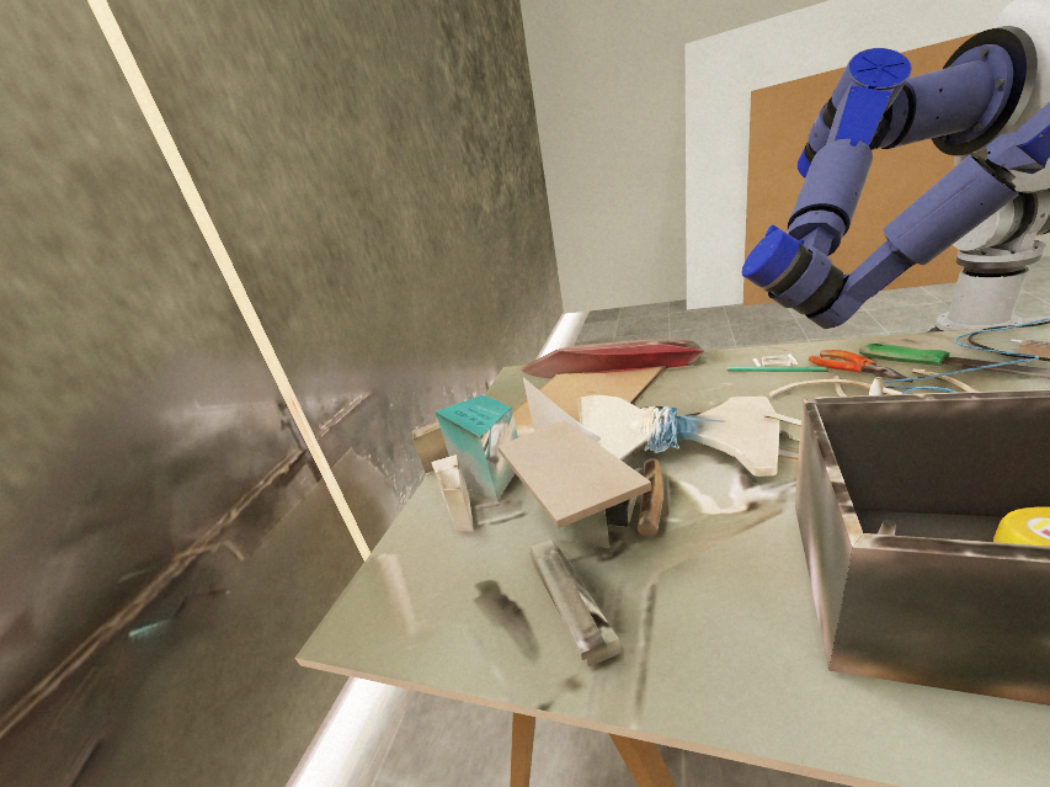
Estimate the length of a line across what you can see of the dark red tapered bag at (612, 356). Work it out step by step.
Actual size ~ 38.3 cm
Opposite edges: (525, 364), (703, 349)
Size in pixels = sqrt((703 - 525)**2 + (364 - 349)**2) = 179 px
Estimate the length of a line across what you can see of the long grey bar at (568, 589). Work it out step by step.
Actual size ~ 13.9 cm
Opposite edges: (544, 542), (605, 659)
Size in pixels = sqrt((605 - 544)**2 + (659 - 542)**2) = 132 px
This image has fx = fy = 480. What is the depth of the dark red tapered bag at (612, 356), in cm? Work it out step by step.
Distance = focal length * actual size / size in pixels = 480 * 38.3 / 179 = 102.7 cm
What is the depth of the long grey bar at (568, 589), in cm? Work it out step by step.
Distance = focal length * actual size / size in pixels = 480 * 13.9 / 132 = 50.5 cm
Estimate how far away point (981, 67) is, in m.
0.735
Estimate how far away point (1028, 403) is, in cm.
44.4
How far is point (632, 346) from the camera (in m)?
1.016
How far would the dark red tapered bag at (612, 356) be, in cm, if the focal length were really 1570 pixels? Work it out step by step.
Distance = focal length * actual size / size in pixels = 1570 * 38.3 / 179 = 335.9 cm
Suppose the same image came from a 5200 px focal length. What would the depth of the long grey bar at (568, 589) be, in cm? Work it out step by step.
Distance = focal length * actual size / size in pixels = 5200 * 13.9 / 132 = 547.6 cm
